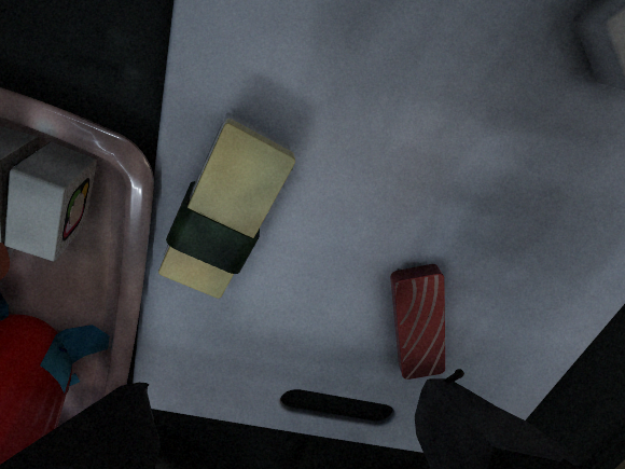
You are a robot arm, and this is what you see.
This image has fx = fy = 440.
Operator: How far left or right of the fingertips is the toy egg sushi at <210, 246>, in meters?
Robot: Left 0.033 m
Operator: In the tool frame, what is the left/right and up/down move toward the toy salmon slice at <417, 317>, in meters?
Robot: Right 0.072 m / down 0.053 m
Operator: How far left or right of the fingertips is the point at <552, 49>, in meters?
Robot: Right 0.110 m
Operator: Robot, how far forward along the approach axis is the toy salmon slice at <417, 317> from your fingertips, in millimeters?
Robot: Approximately 137 mm
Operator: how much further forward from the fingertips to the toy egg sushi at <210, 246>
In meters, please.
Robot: Approximately 0.101 m
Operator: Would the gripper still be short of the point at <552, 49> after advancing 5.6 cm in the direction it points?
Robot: Yes
